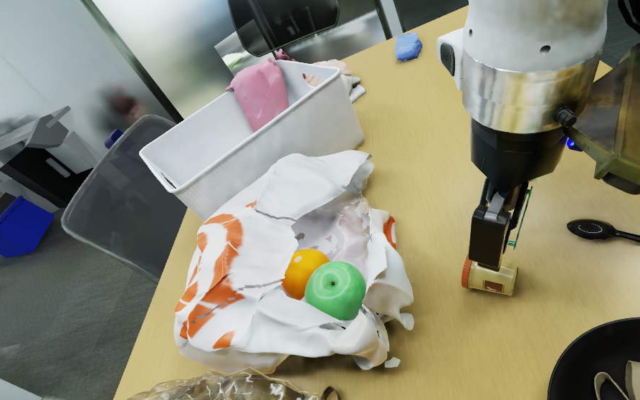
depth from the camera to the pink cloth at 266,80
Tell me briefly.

Estimated at 94.6 cm.

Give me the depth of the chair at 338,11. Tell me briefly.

About 212.0 cm.

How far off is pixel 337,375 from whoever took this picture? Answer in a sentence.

It's roughly 47.2 cm from the lens.

